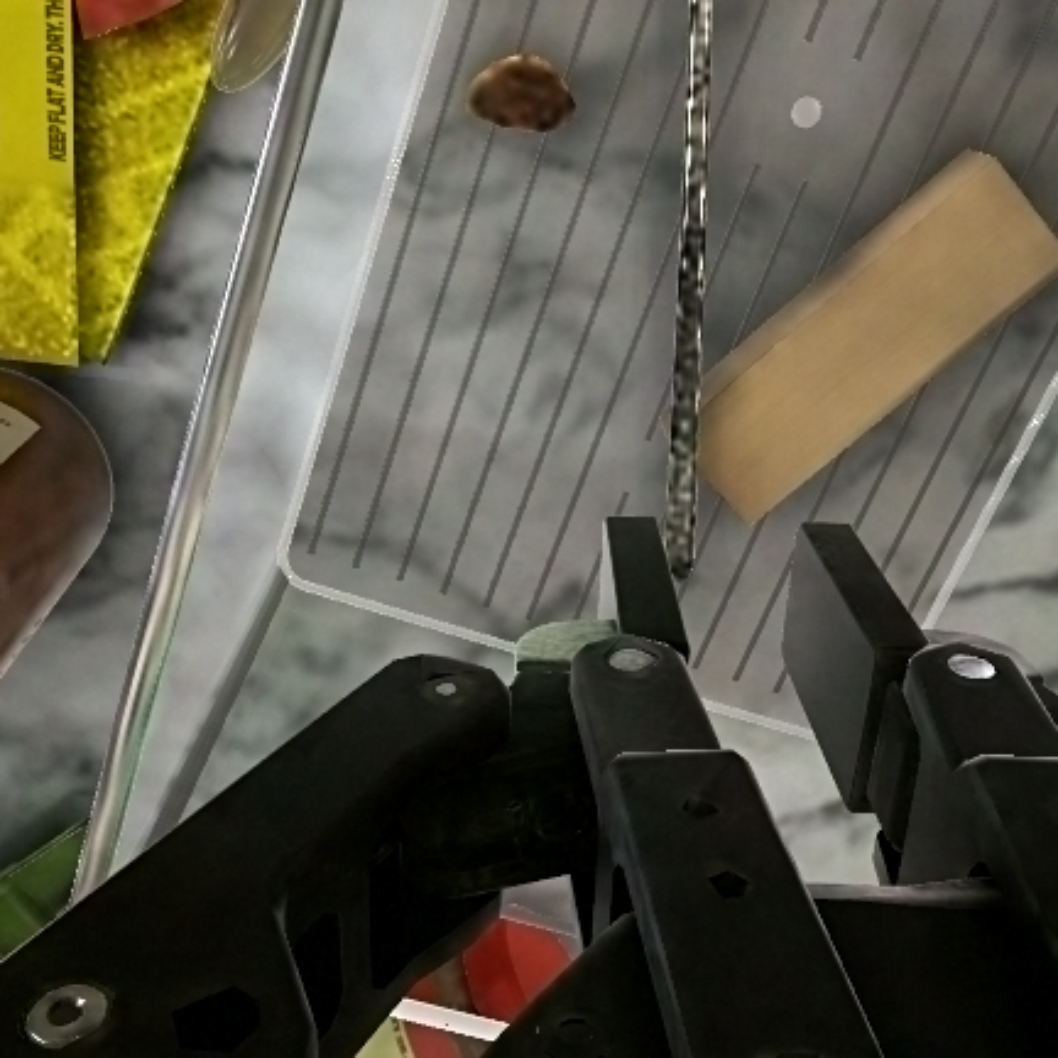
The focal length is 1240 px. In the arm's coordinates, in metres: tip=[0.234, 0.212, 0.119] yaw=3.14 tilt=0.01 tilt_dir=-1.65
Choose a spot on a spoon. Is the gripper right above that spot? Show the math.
Spoon: at (699, 74)
Going straight down, the gripper lands at: (650, 402)
Error right in the picture: about 0.003 m
Error up in the picture: about 0.063 m
Picture right, in the arm's axes = (cos(yaw), sin(yaw)) = (cos(3.14), sin(3.14)) = (-1.000, 0.002)
Picture up, in the arm's axes = (-sin(yaw), cos(yaw)) = (-0.002, -1.000)
Move = error right * picture right + error up * picture up = 0.003 * (-1.000, 0.002) + 0.063 * (-0.002, -1.000) = (-0.003, -0.063) m
Goal = tip + move = (0.234, 0.212) + (-0.003, -0.063) = (0.231, 0.149) m
Length of the move = sqrt((-0.003)^2 + (-0.063)^2) = 0.063 m
Lined up (within 0.02 m)? 0.063 >= 0.02, so no
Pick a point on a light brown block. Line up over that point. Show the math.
Light brown block: at (841, 326)
Going straight down, the gripper lands at: (650, 402)
Error right in the picture: about 0.032 m
Error up in the picture: about 0.020 m
Picture right, in the arm's axes = (cos(yaw), sin(yaw)) = (cos(3.14), sin(3.14)) = (-1.000, 0.002)
Picture up, in the arm's axes = (-sin(yaw), cos(yaw)) = (-0.002, -1.000)
Move = error right * picture right + error up * picture up = 0.032 * (-1.000, 0.002) + 0.020 * (-0.002, -1.000) = (-0.032, -0.020) m
Goal = tip + move = (0.234, 0.212) + (-0.032, -0.020) = (0.202, 0.192) m
Length of the move = sqrt((-0.032)^2 + (-0.020)^2) = 0.038 m
Lined up before the move (within 0.02 m)? 0.038 >= 0.02, so no
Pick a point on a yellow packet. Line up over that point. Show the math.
Yellow packet: at (118, 131)
Going straight down, the gripper lands at: (650, 402)
Error right in the picture: about -0.101 m
Error up in the picture: about 0.050 m
Picture right, in the arm's axes = (cos(yaw), sin(yaw)) = (cos(3.14), sin(3.14)) = (-1.000, 0.002)
Picture up, in the arm's axes = (-sin(yaw), cos(yaw)) = (-0.002, -1.000)
Move = error right * picture right + error up * picture up = -0.101 * (-1.000, 0.002) + 0.050 * (-0.002, -1.000) = (0.101, -0.050) m
Goal = tip + move = (0.234, 0.212) + (0.101, -0.050) = (0.335, 0.162) m
Length of the move = sqrt(0.101^2 + (-0.050)^2) = 0.113 m
Lined up before the move (within 0.02 m)? 0.113 >= 0.02, so no
